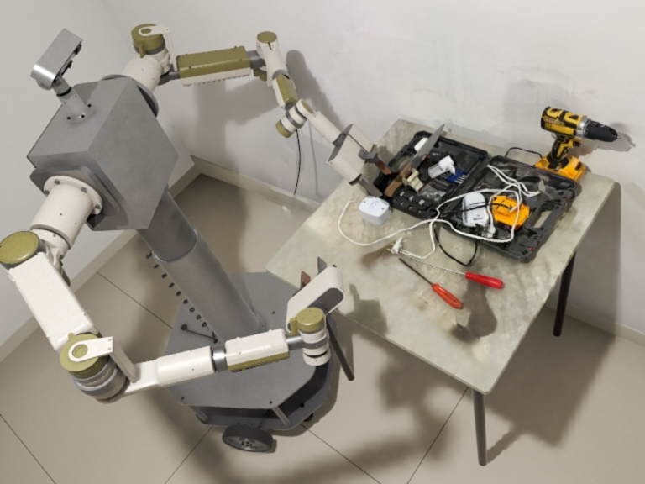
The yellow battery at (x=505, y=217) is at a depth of 1.5 m.
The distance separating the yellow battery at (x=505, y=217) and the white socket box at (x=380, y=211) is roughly 0.4 m.
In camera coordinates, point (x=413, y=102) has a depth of 1.8 m.
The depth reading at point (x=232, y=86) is 2.4 m.
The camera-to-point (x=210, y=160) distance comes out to 3.2 m.
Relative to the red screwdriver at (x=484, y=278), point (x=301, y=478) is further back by 0.7 m.
